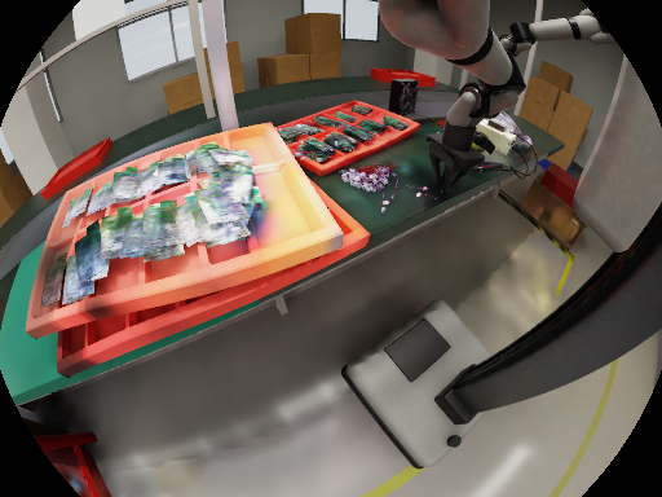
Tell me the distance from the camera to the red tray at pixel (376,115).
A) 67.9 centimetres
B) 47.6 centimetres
A

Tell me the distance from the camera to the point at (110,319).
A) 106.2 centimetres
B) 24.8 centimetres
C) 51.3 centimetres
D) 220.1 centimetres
B

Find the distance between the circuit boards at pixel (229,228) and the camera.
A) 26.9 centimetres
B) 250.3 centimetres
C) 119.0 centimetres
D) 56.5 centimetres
A

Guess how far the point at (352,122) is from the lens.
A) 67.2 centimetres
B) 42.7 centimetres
A

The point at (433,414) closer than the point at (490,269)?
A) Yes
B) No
A

